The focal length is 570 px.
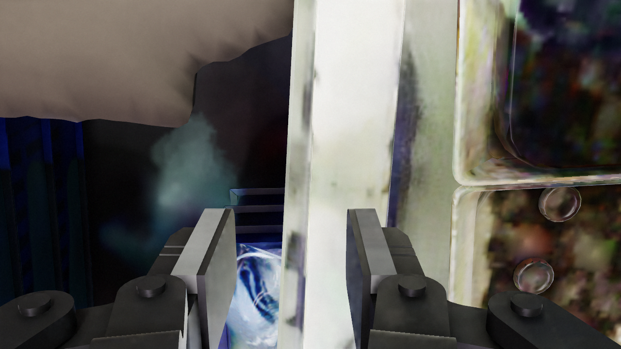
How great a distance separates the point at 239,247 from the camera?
2.594ft

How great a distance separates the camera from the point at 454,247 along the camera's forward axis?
0.625 ft

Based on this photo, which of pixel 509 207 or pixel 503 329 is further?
pixel 509 207

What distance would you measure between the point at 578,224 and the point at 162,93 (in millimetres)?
311

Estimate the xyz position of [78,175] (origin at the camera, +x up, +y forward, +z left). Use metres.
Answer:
(-0.001, 1.080, 0.440)

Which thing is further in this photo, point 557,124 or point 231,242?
point 557,124

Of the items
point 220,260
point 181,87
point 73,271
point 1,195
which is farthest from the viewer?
point 73,271

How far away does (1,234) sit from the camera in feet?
2.620

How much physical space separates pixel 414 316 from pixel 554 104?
0.113 metres

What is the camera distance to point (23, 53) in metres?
0.394

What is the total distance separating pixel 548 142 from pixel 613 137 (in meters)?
0.021

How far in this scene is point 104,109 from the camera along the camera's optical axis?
0.435 metres

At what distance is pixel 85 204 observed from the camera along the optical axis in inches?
43.27

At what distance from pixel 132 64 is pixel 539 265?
0.307 meters

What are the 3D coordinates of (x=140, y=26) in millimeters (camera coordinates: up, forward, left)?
(102, 392, 117)

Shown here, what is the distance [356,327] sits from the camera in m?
0.121

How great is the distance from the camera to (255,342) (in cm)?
81.6
